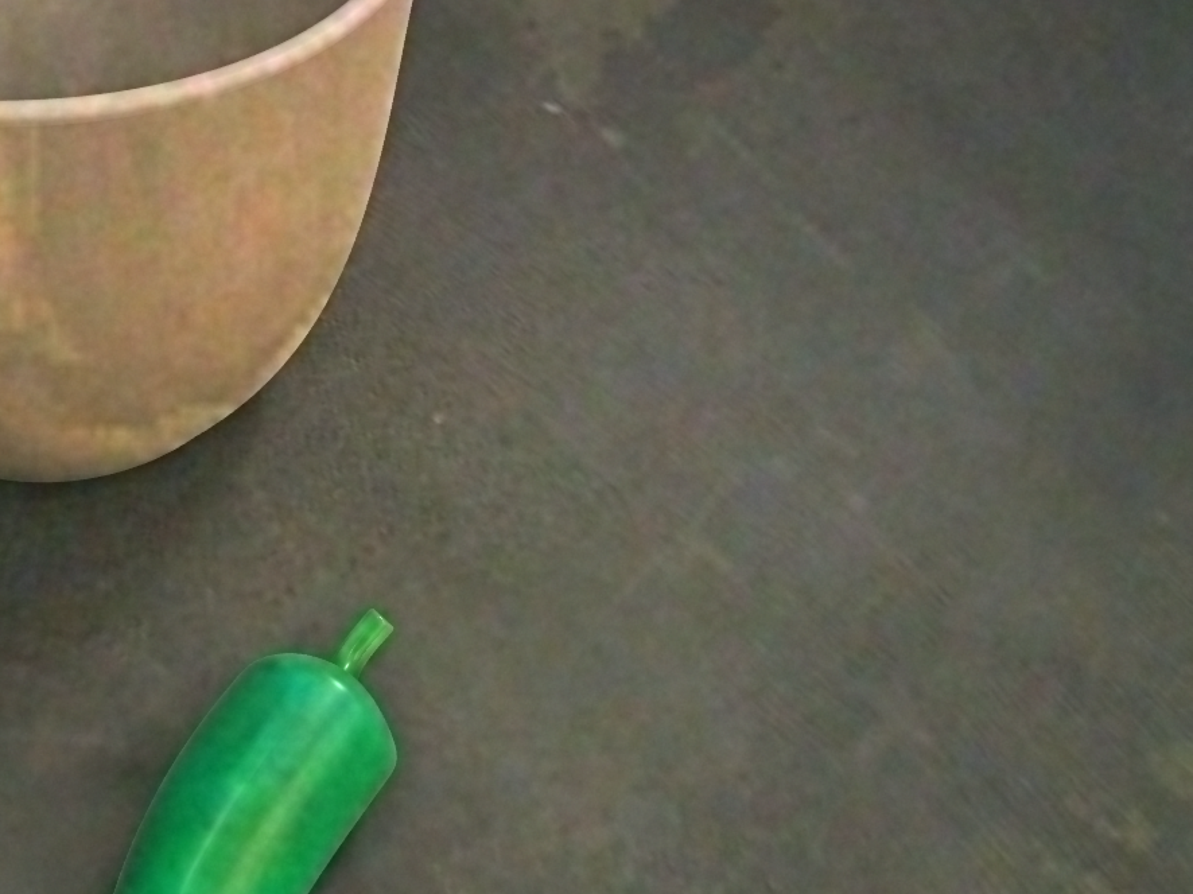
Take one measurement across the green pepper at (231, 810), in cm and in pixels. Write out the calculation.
Actual span ≈ 2.7 cm
Opposite edges: (168, 772), (324, 868)
Span in the image = √((324 − 168)² + (868 − 772)²) = 183 px
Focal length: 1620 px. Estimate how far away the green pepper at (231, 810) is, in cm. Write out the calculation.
Depth = focal length × actual span ÷ span in the image = 1620 × 2.7 ÷ 183 = 23.9 cm
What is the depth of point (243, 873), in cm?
23.0
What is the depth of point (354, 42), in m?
0.23
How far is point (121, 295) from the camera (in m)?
0.23
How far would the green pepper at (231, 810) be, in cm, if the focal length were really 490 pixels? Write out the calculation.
Depth = focal length × actual span ÷ span in the image = 490 × 2.7 ÷ 183 = 7.2 cm
